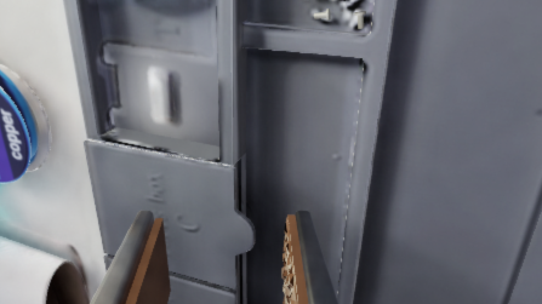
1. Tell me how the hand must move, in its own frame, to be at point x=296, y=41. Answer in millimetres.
right: 18 millimeters / up: 55 millimeters / forward: 10 millimeters
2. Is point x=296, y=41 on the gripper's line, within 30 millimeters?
no
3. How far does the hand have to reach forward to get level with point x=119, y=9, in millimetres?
approximately 33 millimeters
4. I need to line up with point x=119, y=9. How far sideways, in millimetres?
left: 29 millimeters
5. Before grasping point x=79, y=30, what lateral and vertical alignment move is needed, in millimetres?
left: 40 millimeters / up: 54 millimeters
